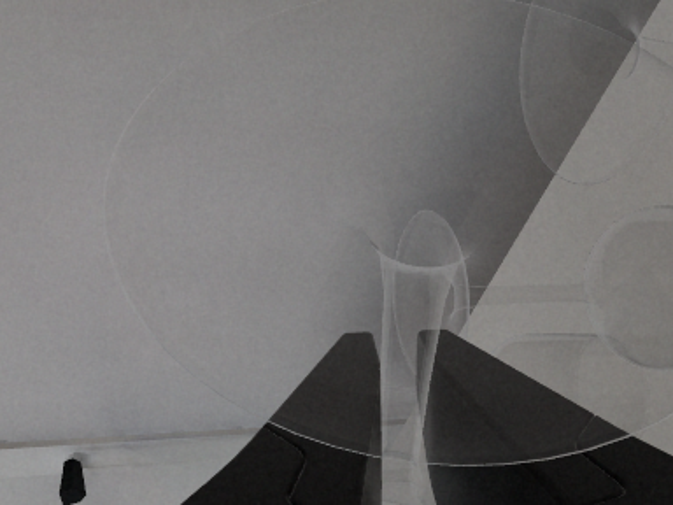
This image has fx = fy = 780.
How much farther the spot at <226, 458> is than the spot at <242, 4> from the camera: 50 cm.
The segment joining the spot at <58, 297> and the clear wine glass located at <589, 213> has a length of 69 cm.
Between the spot at <148, 353> and the spot at <265, 479>, the one more in the foreground is the spot at <265, 479>.
The distance between the camera and the clear wine glass located at <589, 213> comes out to 7 cm.
In this photo, of the spot at <58, 297> and the spot at <118, 95>, the one closer to the camera is the spot at <118, 95>.
The estimated distance from the spot at <125, 69> to the spot at <226, 458> is 63 cm.
distance from the spot at <148, 353> to the spot at <242, 4> is roughly 42 cm
Measured point to point, the spot at <118, 95> and the spot at <265, 479> are 52 cm apart.
